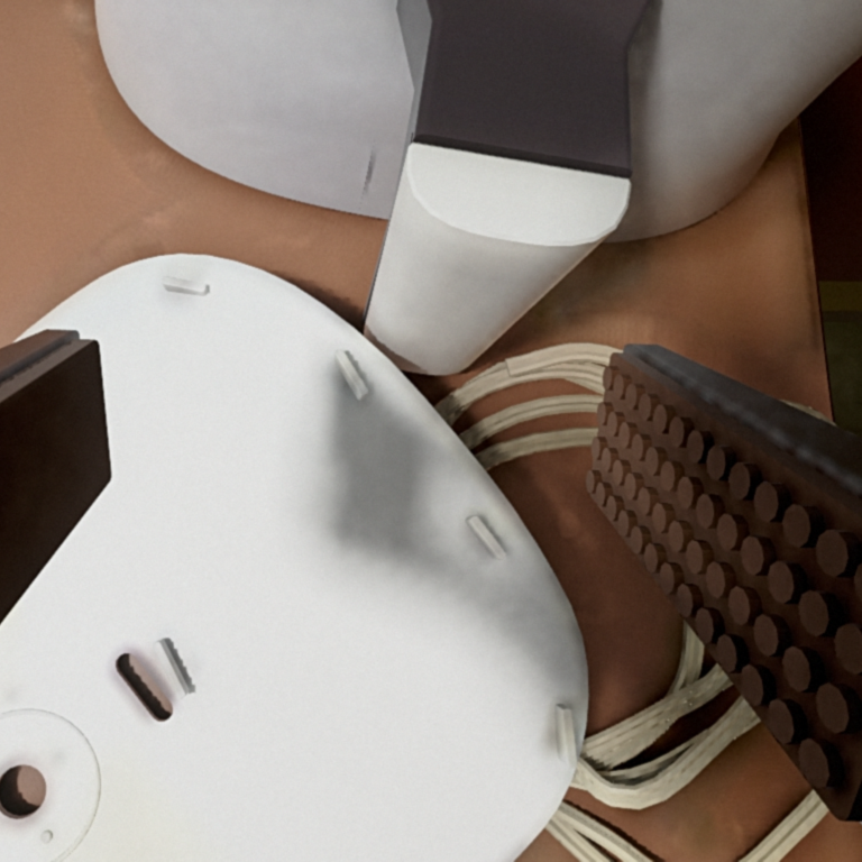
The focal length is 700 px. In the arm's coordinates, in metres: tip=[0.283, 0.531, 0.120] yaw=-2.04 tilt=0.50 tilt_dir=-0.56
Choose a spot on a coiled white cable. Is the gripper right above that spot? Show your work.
Coiled white cable: pixel (593, 761)
Spot straight below the gripper: (328, 459)
Offset right in the image ≈ 0.075 m
Offset up in the image ≈ -0.080 m
Image right, in the arm's axes = (cos(yaw), sin(yaw)) = (cos(-2.04), sin(-2.04)) = (-0.452, -0.892)
Image up, in the arm's axes = (-sin(yaw), cos(yaw)) = (0.892, -0.452)
Move = offset right * image right + offset up * image up = 0.075 * (-0.452, -0.892) + (-0.080) * (0.892, -0.452) = (-0.105, -0.031) m
Goal = tip + move = (0.283, 0.531) + (-0.105, -0.031) = (0.178, 0.500) m
Length of the move = sqrt((-0.105)^2 + (-0.031)^2) = 0.109 m
Lined up (within 0.02 m)? 0.109 >= 0.02, so no
